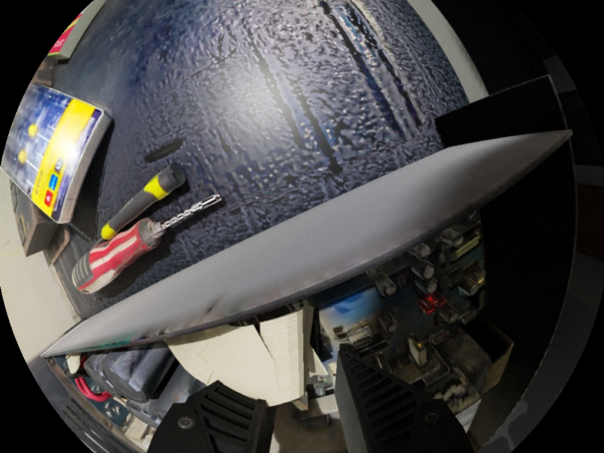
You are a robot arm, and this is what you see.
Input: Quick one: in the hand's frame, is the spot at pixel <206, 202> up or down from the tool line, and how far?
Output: up by 0.083 m
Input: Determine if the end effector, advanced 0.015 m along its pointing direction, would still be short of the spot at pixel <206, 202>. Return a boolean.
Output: true
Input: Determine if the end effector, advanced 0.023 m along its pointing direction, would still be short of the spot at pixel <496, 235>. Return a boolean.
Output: false
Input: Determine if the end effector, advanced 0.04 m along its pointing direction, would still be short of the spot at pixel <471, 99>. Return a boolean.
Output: false
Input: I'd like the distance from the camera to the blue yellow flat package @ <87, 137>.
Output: 0.088 m
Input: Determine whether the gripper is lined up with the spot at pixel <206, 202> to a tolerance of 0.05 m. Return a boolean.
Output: false
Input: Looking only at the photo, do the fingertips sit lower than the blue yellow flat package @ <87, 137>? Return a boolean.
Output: true
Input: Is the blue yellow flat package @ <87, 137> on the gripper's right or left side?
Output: left
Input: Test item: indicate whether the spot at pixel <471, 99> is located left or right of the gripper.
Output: right
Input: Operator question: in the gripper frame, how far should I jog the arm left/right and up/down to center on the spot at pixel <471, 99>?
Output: right by 0.129 m, then up by 0.167 m
